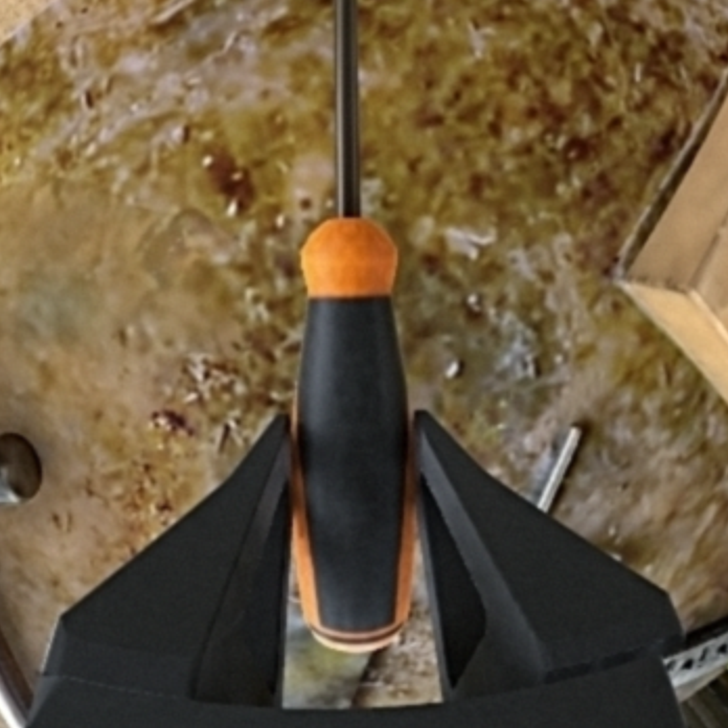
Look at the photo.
In camera coordinates, the spot at pixel 542,291 has a depth of 6.7 inches.
In camera coordinates, the spot at pixel 595,38 has a depth of 5.9 inches.
In camera coordinates, the grey slotted metal plate located at 680,666 has a depth of 8.3 inches.
In camera coordinates, the spot at pixel 226,216 has a depth of 6.3 inches.
In camera coordinates, the spot at pixel 128,88 has a depth of 5.8 inches.
In camera coordinates, the spot at pixel 306,668 has a depth of 7.7 inches.
The spot at pixel 417,385 appears at a camera distance of 6.9 inches.
The spot at pixel 191,262 sits 6.4 inches from the camera.
